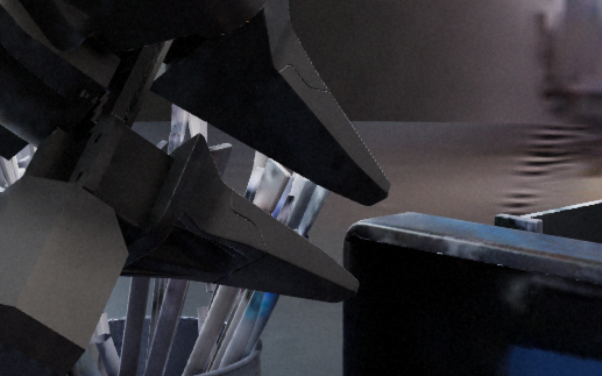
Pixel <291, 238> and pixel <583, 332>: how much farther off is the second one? 6.1cm
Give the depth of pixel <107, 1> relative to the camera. 30.4cm
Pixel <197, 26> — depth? 30.2cm
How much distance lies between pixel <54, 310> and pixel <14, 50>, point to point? 6.4cm
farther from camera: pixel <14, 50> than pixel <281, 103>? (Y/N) N
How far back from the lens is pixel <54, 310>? 29.6cm
